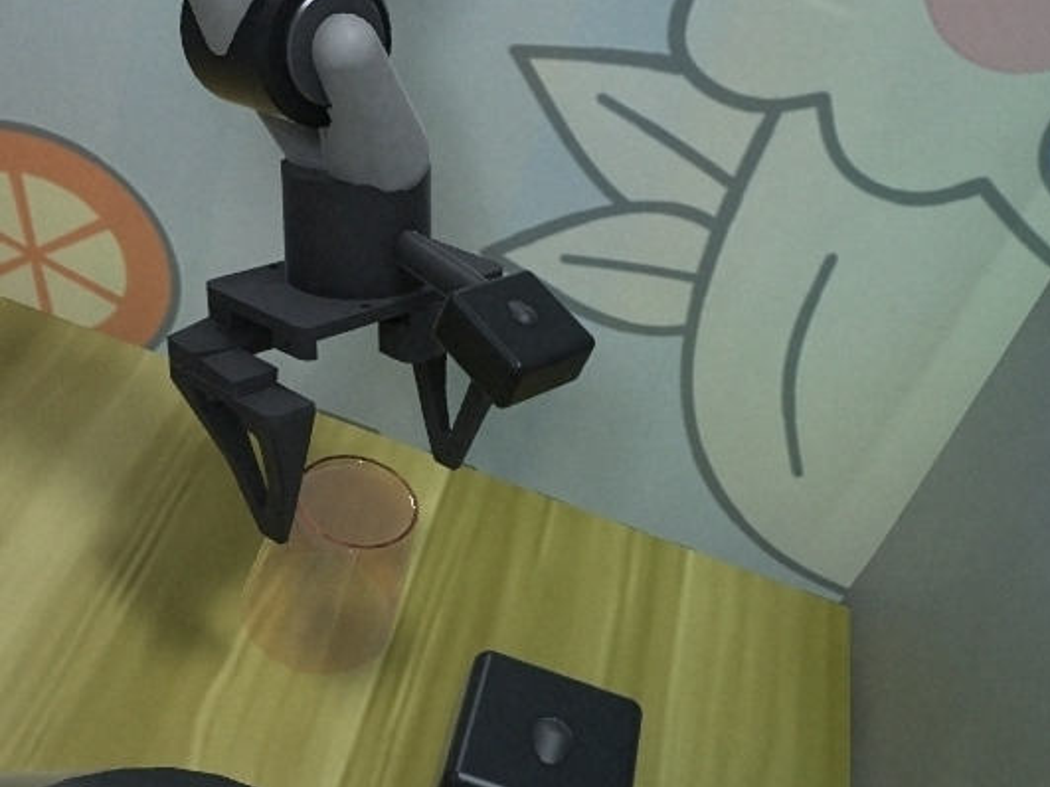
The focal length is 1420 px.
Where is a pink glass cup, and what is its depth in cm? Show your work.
Location: (301, 586)
Edges: (293, 670), (381, 463)
Size in pixels = √((381 − 293)² + (670 − 463)²) = 225 px
True size ≈ 9.8 cm
Depth = focal length × true size / size in pixels = 1420 × 9.8 / 225 = 61.8 cm
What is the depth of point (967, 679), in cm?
60.2
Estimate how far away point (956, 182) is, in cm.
64.8
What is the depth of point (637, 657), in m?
0.704
